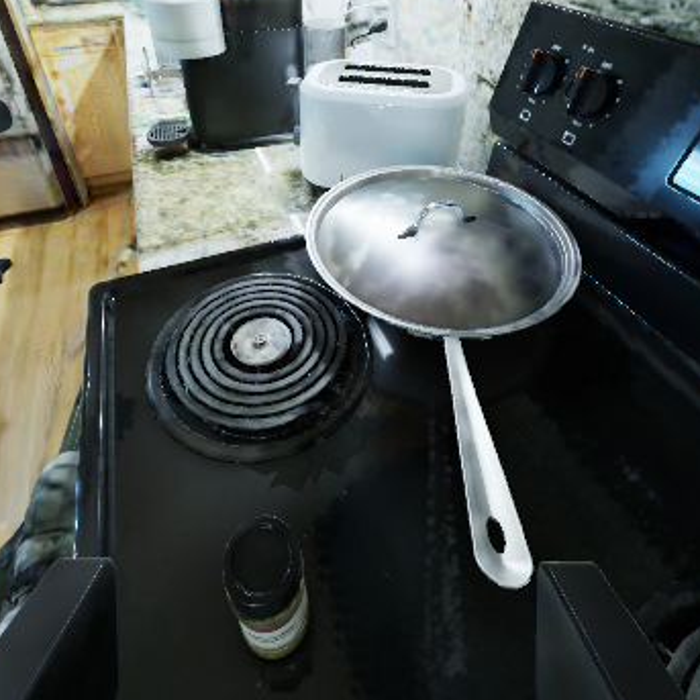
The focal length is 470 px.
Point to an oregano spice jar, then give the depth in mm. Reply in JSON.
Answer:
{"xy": [290, 629], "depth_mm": 346}

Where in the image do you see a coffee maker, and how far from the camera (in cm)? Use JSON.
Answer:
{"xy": [254, 70], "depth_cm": 75.4}

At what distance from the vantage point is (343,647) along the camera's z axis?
14.97 inches

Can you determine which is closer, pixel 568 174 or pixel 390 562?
pixel 390 562

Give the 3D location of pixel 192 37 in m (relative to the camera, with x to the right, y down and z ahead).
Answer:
(-0.272, -0.543, 0.651)

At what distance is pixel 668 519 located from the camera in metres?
0.43

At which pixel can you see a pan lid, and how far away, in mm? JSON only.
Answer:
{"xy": [472, 250], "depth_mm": 513}

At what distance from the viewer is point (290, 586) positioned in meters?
0.30

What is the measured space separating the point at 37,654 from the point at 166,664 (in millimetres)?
358

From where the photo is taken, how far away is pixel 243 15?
26.37 inches

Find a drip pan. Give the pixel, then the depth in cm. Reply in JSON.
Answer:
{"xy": [684, 601], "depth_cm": 39.8}

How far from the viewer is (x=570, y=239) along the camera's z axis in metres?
0.53

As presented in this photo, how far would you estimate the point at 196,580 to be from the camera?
0.40 metres

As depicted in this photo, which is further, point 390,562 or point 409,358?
point 409,358

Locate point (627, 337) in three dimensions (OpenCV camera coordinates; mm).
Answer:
(296, -37, 528)

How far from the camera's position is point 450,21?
698 millimetres

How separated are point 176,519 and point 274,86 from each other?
0.75 m

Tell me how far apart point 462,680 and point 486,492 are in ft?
0.40

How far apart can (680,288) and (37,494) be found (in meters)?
0.65

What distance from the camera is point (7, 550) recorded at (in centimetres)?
49.3
